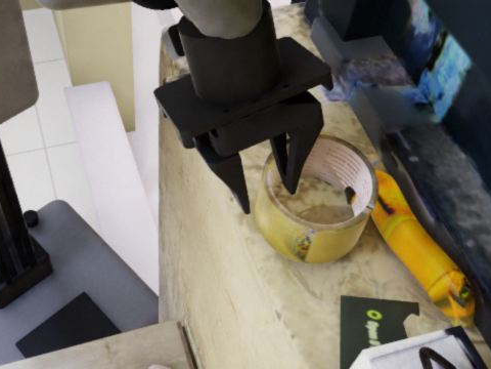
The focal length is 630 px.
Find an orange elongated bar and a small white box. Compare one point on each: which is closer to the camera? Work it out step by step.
Orange elongated bar: at (412, 235), depth: about 47.0 cm
Small white box: at (459, 331), depth: about 40.8 cm
Comparison: 40.8 < 47.0
Closer to the camera: small white box
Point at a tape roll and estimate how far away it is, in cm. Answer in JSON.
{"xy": [325, 159], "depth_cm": 50.5}
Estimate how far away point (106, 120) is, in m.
2.138
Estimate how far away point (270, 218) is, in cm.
46.5
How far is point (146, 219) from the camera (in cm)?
191.4
